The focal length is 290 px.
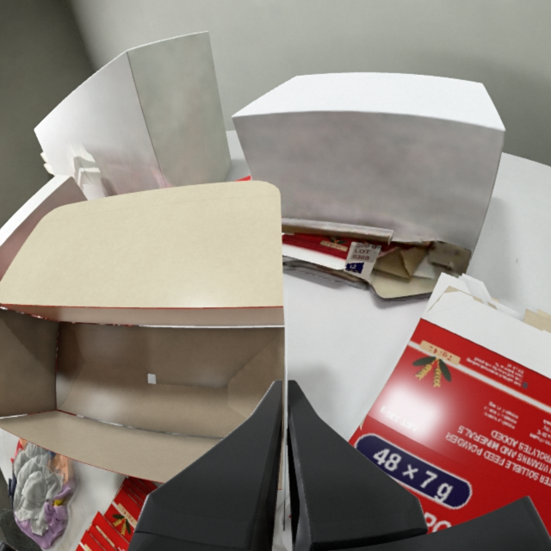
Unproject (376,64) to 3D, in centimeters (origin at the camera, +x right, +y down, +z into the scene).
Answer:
(38.6, -80.7, 83.3)

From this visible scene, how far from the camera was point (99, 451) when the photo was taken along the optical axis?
0.138 m

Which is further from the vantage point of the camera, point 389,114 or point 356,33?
point 356,33

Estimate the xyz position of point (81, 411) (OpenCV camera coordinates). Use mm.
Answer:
(-188, 131, 210)

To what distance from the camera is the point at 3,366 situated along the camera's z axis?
0.498 feet

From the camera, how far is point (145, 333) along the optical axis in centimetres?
22.9

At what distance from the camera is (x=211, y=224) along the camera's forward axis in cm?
17.9

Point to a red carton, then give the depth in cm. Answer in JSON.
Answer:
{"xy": [114, 534], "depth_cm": 19.1}

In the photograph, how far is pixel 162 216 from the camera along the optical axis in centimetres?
18.8

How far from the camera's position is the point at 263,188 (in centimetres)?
20.3

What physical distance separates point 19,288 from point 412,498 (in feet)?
0.801

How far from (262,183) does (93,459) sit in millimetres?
223

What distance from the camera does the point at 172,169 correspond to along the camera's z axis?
0.346 metres

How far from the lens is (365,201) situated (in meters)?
0.333

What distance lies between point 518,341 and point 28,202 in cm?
69.9

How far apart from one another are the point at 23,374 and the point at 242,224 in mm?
237

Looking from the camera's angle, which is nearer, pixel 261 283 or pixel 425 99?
pixel 261 283

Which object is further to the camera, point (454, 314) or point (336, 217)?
point (336, 217)
